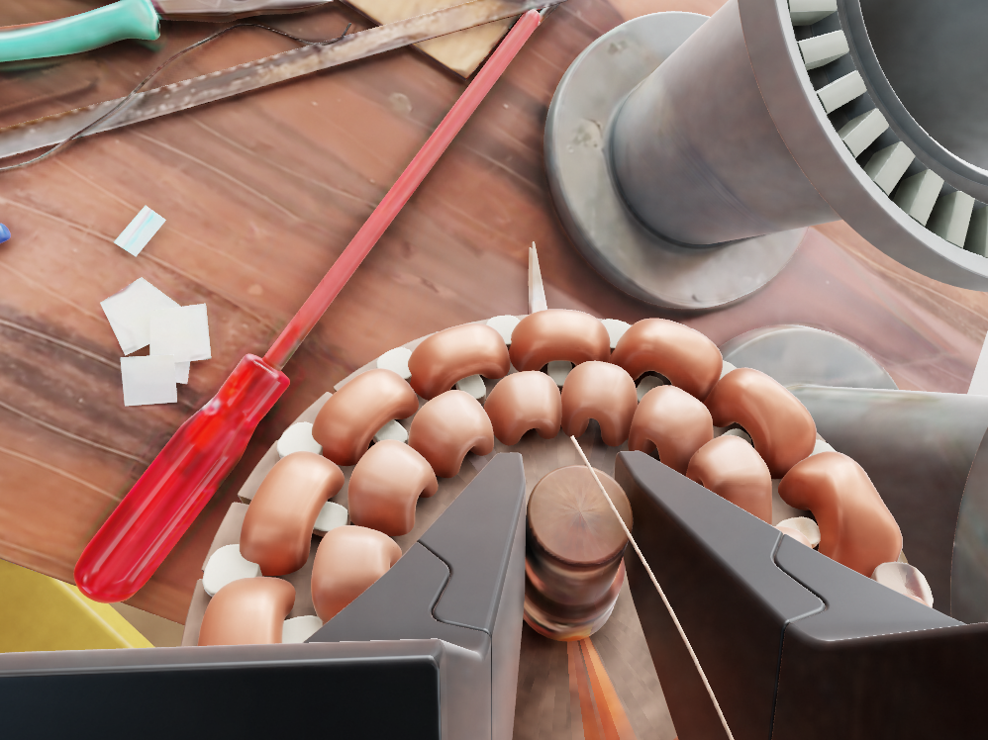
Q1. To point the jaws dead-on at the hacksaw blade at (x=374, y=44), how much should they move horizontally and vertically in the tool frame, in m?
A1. To line the gripper up with the hacksaw blade at (x=374, y=44) in its own frame, it should move 0.062 meters left and 0.095 meters up.

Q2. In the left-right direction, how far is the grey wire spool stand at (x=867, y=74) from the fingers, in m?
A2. The left/right gap between the gripper fingers and the grey wire spool stand at (x=867, y=74) measures 0.083 meters right.

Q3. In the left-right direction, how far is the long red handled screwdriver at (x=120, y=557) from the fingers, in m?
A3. The left/right gap between the gripper fingers and the long red handled screwdriver at (x=120, y=557) measures 0.147 meters left.

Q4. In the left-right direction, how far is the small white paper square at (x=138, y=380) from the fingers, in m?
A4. The left/right gap between the gripper fingers and the small white paper square at (x=138, y=380) measures 0.152 meters left.

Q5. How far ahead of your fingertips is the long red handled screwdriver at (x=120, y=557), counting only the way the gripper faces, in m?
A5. The axial distance from the jaws to the long red handled screwdriver at (x=120, y=557) is 0.118 meters.

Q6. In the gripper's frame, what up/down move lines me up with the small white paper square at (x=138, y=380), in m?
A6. The TCP, moving up or down in gripper coordinates to center on the small white paper square at (x=138, y=380), needs to go 0.040 meters down.

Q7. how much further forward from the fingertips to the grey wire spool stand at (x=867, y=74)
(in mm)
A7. The fingertips would draw level with the grey wire spool stand at (x=867, y=74) after a forward move of 68 millimeters.

